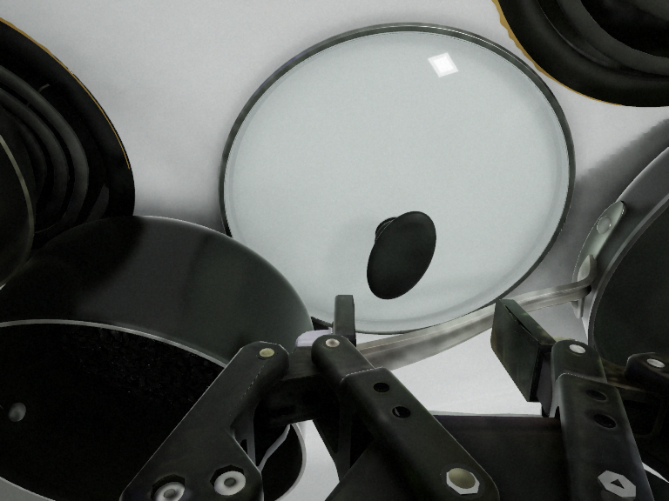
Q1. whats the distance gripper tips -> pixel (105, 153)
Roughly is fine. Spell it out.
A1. Twenty-two centimetres.

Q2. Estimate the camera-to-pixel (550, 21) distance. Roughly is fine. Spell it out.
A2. Twenty-three centimetres.

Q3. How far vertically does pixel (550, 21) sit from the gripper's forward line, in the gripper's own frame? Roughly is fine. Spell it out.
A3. Up thirteen centimetres.

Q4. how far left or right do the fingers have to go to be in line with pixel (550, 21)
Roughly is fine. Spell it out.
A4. Right eight centimetres.

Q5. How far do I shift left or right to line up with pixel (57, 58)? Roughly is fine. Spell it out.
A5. Left twenty centimetres.

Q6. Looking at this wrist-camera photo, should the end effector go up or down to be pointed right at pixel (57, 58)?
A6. Up.

